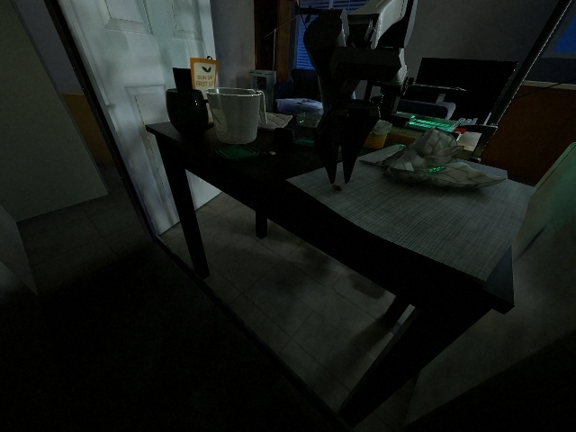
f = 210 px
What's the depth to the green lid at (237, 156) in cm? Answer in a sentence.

The green lid at (237, 156) has a depth from the camera of 49.8 centimeters.

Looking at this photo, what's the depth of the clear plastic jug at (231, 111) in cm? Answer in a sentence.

The distance from the camera to the clear plastic jug at (231, 111) is 50.5 centimeters.

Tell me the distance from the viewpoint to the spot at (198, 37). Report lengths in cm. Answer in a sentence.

The spot at (198, 37) has a depth from the camera of 120.8 centimeters.

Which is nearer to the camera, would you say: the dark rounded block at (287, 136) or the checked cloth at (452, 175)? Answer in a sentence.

Depth-wise, of the dark rounded block at (287, 136) and the checked cloth at (452, 175), the nearer is the checked cloth.

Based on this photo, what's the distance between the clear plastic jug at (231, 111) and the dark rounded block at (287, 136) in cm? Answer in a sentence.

The straight-line distance between the clear plastic jug at (231, 111) and the dark rounded block at (287, 136) is 14.9 centimeters.

